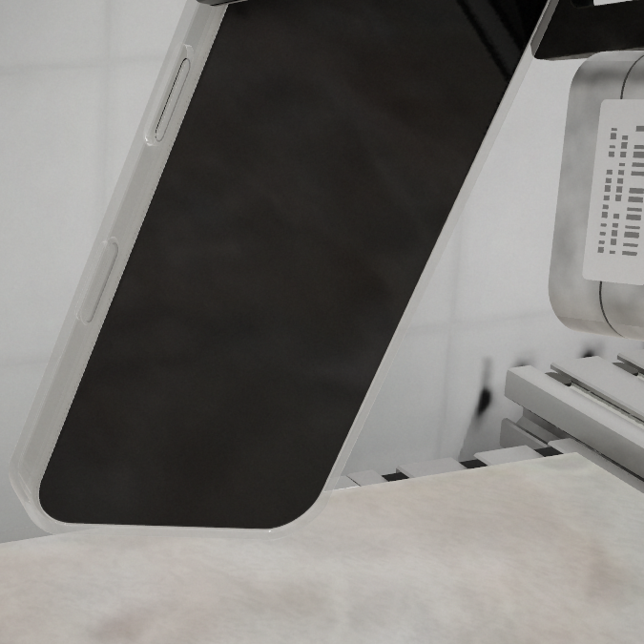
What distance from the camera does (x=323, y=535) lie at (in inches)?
23.99

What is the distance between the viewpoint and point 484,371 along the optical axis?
765mm

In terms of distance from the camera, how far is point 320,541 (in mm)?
606

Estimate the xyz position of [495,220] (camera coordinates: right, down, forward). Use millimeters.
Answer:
(61, -35, 746)

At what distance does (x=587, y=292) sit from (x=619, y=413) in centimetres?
42.9

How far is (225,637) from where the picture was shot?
546 mm

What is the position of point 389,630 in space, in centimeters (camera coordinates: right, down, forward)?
(1.8, 8.0, 55.6)

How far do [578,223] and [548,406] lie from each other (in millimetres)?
430

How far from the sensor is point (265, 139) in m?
0.407

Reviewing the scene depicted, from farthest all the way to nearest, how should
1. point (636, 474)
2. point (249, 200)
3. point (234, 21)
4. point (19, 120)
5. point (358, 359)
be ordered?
point (636, 474)
point (19, 120)
point (358, 359)
point (249, 200)
point (234, 21)

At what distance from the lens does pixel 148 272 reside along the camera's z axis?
41.2cm

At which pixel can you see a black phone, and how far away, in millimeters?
(246, 405), 443 millimeters

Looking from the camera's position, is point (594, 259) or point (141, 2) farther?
point (141, 2)

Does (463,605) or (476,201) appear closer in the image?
(463,605)

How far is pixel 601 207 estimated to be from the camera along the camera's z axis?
0.306 meters

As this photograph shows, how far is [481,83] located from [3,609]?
211 millimetres

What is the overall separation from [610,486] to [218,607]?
15.3cm

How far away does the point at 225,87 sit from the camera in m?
0.396
